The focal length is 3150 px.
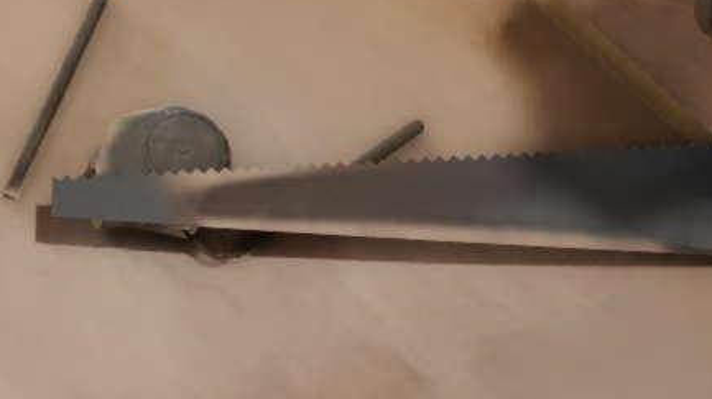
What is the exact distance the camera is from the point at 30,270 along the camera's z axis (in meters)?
1.663

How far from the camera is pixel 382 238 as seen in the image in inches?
65.95

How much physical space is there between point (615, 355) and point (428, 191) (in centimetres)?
13.1

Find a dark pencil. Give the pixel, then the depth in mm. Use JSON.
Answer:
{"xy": [78, 48], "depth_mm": 1704}

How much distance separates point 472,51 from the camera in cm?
171.7

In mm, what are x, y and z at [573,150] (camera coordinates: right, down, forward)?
(117, -27, 1697)

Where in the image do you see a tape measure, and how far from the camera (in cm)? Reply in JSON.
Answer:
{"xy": [191, 130], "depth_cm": 166.1}

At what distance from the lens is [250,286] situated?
1.663 meters

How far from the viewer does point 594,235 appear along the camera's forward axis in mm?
1655

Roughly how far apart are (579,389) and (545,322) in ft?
0.134

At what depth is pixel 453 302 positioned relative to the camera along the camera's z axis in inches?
65.46

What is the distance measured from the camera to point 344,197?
1.649 metres

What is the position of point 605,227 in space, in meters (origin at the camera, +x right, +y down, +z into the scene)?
(0.131, 0.015, 1.658)

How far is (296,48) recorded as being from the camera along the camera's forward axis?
171.6 cm

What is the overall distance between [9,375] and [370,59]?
0.263 m

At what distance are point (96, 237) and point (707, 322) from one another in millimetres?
326
